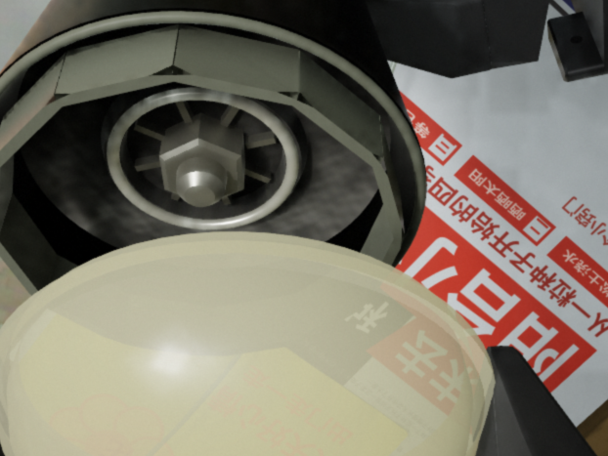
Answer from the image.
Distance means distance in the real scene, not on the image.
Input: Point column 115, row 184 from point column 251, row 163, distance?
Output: 1.9 centimetres
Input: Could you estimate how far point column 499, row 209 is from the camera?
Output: 36.5 centimetres
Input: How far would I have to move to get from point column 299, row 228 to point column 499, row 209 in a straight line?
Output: 24.4 centimetres
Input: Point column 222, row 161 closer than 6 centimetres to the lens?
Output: no
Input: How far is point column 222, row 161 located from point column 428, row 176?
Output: 25.2 centimetres
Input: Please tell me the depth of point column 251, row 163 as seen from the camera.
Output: 12.4 centimetres
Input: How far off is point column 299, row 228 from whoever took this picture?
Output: 13.4 centimetres
